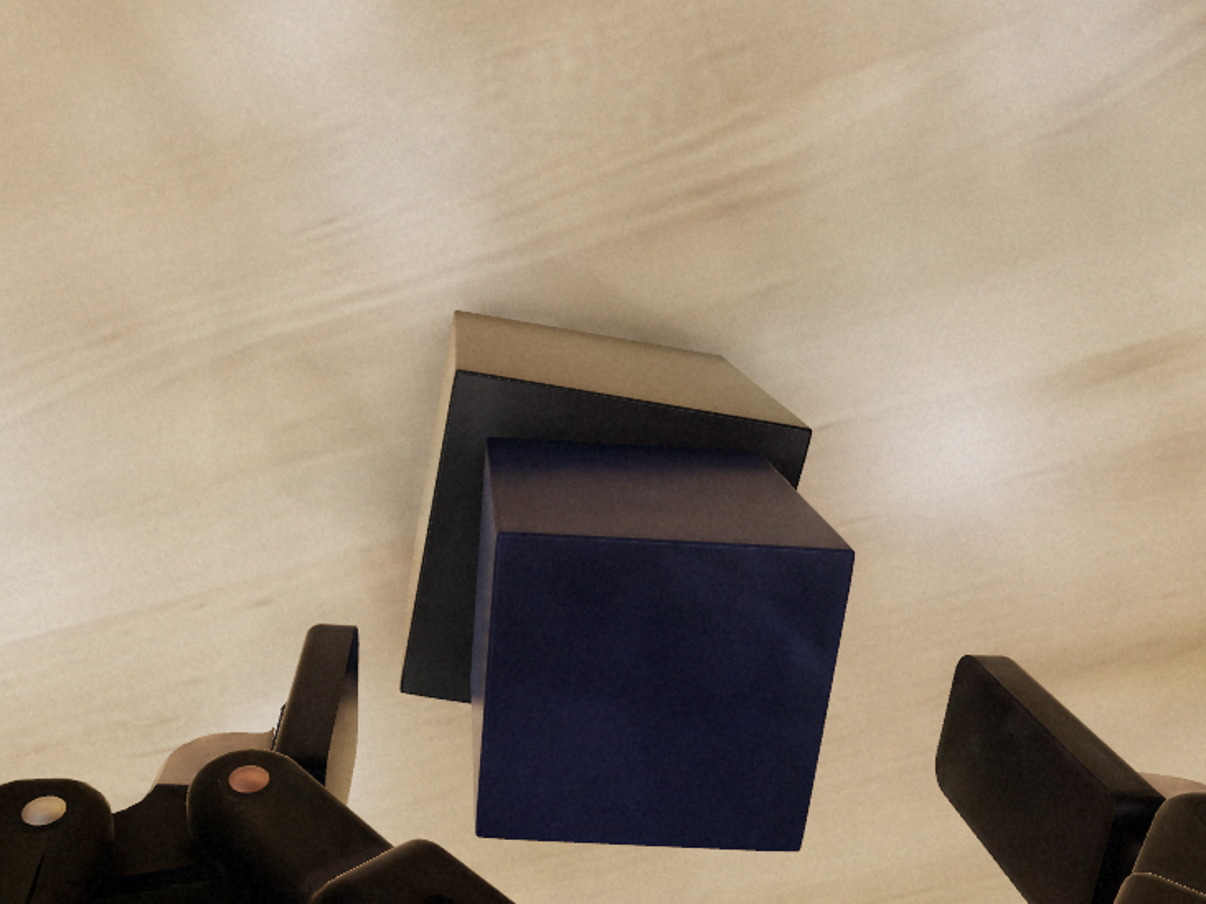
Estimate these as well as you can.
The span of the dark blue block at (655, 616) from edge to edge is 2.1 in.
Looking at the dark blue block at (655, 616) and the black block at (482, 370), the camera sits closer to the dark blue block.
